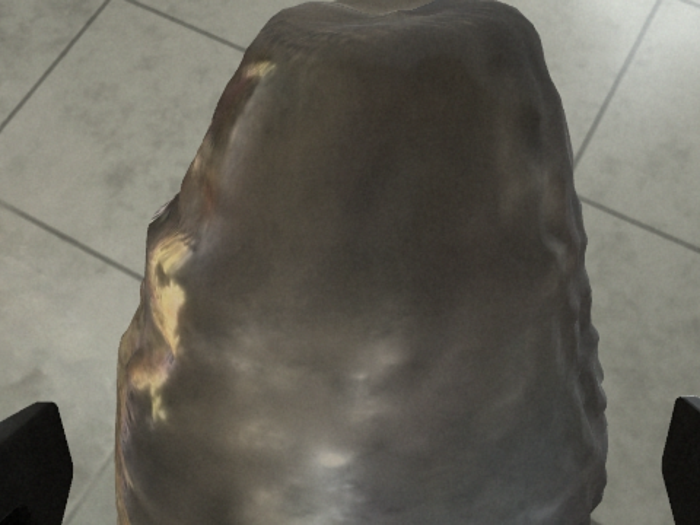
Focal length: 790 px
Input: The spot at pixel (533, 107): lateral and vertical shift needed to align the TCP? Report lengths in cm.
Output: right: 2.1 and up: 4.7
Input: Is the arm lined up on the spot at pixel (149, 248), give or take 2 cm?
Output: no
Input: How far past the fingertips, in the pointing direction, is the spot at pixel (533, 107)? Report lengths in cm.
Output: 0.7
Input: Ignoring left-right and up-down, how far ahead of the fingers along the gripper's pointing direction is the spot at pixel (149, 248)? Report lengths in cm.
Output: 0.7
